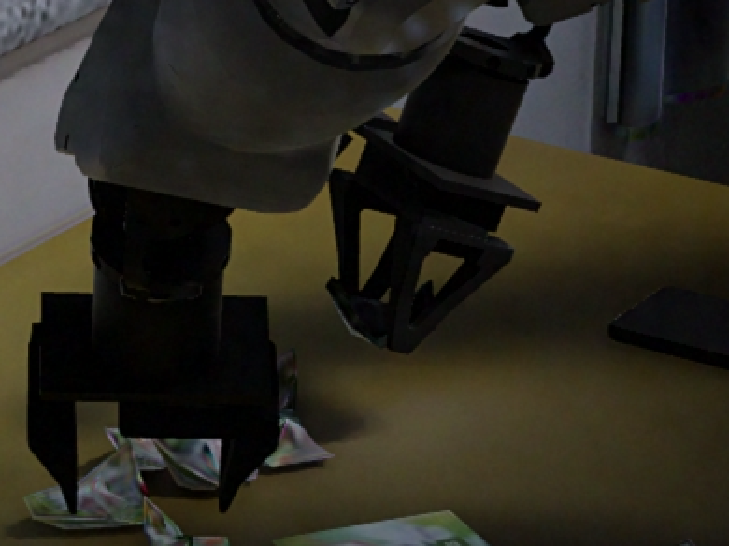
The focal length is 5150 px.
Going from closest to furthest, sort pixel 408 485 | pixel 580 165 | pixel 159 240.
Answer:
pixel 159 240, pixel 408 485, pixel 580 165

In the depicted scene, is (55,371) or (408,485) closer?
(55,371)

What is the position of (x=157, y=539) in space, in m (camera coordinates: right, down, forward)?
(-0.103, 0.133, 2.569)

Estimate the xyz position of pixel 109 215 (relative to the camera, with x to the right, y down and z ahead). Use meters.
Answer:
(-0.109, -0.024, 2.198)

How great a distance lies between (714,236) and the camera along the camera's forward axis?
302.5 cm

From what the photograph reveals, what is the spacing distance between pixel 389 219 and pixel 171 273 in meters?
0.810

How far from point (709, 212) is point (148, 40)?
1.049 meters

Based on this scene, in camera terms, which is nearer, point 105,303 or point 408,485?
point 105,303

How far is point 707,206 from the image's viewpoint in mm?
3070

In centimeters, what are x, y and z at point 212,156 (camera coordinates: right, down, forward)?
(-6.1, -4.7, 205.9)

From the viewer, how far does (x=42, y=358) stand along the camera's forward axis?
7.476ft

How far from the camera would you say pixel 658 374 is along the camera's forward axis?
283.0cm

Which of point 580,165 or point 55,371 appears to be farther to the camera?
point 580,165

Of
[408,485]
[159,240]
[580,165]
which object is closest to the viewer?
[159,240]

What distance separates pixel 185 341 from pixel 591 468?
1.647ft

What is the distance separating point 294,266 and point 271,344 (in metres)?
0.623

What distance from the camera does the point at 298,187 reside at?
6.838 feet

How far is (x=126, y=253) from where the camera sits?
7.211 ft

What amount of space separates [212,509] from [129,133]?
61.1 cm

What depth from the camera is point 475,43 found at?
8.723 ft

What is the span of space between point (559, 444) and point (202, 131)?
737mm

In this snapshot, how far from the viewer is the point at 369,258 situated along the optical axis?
297.3cm

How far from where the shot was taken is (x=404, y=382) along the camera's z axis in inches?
110.56
